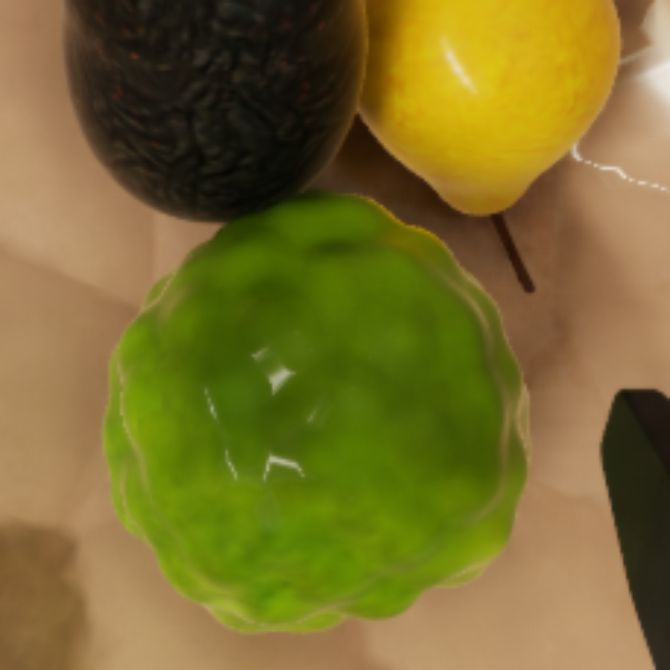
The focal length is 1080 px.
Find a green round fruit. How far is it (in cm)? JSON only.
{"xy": [329, 460], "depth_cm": 15.9}
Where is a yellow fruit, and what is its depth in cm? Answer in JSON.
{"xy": [457, 80], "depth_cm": 19.3}
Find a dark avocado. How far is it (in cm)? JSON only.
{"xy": [258, 39], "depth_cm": 16.2}
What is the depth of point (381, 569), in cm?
16.9
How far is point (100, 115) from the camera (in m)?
0.185
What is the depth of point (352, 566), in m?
0.167
